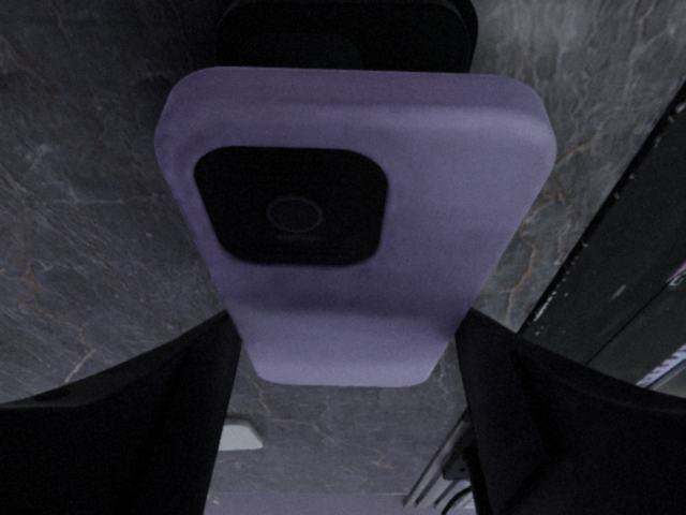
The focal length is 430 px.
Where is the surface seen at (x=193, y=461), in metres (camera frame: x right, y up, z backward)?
(-0.038, -0.051, -0.107)

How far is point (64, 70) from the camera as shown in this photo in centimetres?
15.3

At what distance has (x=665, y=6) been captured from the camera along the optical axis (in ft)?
0.45

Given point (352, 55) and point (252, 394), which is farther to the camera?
point (252, 394)

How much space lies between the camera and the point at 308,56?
12.4cm

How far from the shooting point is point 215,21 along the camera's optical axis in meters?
0.14

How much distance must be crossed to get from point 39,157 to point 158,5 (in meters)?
0.09

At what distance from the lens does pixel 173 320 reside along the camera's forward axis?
273mm

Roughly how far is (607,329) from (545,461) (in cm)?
23.2

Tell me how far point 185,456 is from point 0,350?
0.938 feet

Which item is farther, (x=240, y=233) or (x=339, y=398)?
(x=339, y=398)

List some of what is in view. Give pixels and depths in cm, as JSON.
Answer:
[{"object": "phone", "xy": [312, 269], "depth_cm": 10.7}]

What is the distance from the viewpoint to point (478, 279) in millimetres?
112

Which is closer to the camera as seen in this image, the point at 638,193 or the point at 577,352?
the point at 638,193

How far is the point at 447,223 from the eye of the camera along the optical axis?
0.302 feet

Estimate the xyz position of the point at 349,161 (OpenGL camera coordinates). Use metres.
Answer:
(0.001, 0.017, -0.077)

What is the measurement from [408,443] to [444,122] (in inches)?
17.26

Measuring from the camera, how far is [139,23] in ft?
0.46
